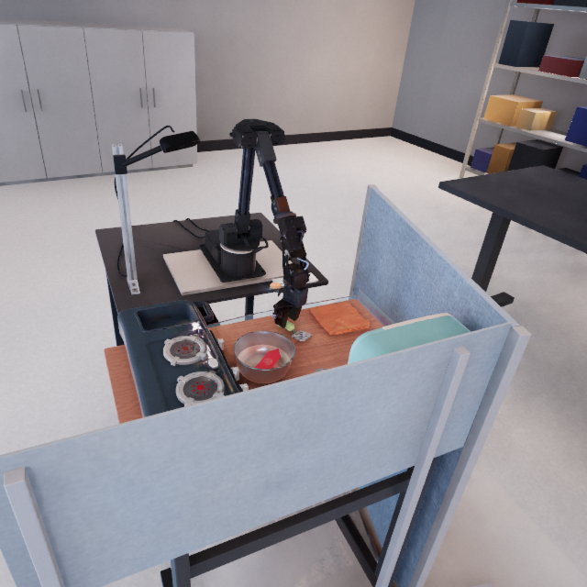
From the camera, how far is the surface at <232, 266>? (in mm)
1171 mm
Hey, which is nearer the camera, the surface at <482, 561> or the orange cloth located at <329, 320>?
the orange cloth located at <329, 320>
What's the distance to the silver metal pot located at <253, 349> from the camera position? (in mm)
965 mm
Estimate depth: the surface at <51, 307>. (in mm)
2260 mm
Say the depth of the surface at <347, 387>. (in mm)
677 mm
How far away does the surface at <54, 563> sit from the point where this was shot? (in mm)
579 mm
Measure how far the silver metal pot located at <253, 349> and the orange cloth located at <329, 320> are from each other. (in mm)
206 mm
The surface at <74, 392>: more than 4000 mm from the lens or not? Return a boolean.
false
